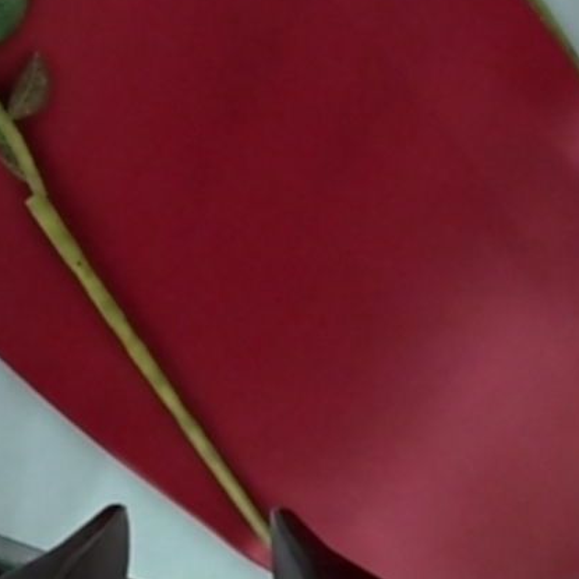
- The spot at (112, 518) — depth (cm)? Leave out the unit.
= 11.8
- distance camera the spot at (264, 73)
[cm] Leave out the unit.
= 20.0
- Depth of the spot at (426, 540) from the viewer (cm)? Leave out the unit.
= 26.9
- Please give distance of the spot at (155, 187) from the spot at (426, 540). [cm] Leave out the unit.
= 22.2
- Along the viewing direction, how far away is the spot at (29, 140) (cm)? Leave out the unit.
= 18.9
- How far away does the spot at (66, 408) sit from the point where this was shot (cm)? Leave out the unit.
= 21.3
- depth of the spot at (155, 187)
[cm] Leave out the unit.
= 20.3
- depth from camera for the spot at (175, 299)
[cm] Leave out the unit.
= 21.5
